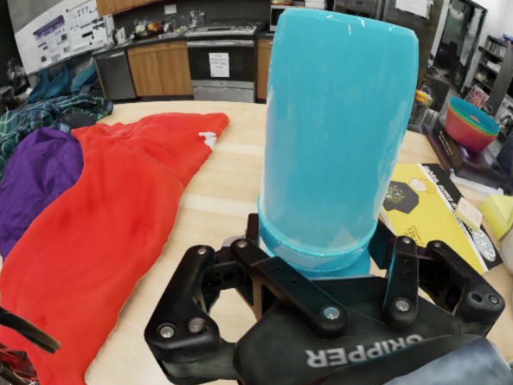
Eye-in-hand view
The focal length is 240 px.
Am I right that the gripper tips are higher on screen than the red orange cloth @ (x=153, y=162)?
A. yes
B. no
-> B
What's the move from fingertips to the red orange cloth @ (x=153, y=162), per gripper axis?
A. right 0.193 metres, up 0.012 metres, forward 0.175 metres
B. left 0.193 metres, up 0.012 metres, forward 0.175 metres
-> B
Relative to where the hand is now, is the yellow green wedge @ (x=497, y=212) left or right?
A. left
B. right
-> B
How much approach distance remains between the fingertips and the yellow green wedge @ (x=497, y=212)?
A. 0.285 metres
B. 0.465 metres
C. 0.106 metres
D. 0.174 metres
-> C
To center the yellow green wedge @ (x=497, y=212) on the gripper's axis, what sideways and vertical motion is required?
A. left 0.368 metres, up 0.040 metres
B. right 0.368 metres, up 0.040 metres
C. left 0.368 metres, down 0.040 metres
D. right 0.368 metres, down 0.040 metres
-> D
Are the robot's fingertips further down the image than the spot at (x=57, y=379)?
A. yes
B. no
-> B
